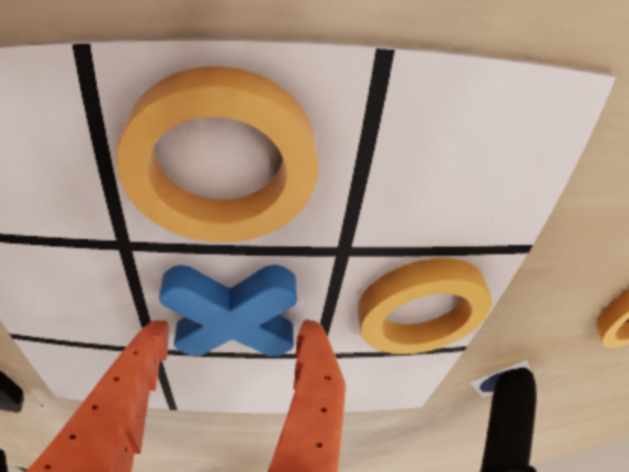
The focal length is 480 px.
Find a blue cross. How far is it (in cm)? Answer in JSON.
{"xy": [277, 294], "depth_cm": 12.5}
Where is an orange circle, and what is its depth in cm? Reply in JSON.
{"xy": [464, 318], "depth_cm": 13.9}
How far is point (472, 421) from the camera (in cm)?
23.4
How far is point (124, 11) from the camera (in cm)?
8.6
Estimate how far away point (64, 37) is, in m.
0.09
